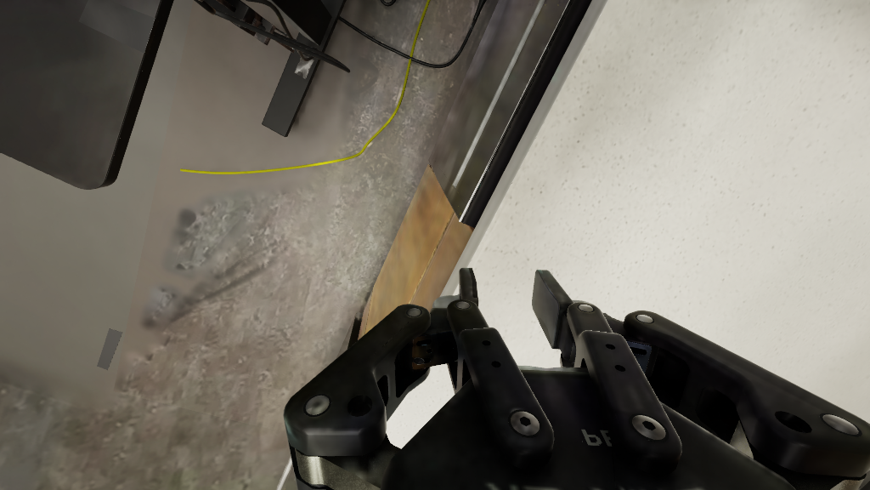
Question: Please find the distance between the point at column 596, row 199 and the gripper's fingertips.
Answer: 147 millimetres

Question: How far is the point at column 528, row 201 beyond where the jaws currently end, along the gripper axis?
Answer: 105 millimetres

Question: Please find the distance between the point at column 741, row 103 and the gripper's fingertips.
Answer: 249 millimetres

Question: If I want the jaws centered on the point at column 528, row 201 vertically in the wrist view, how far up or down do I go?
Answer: up 23 millimetres

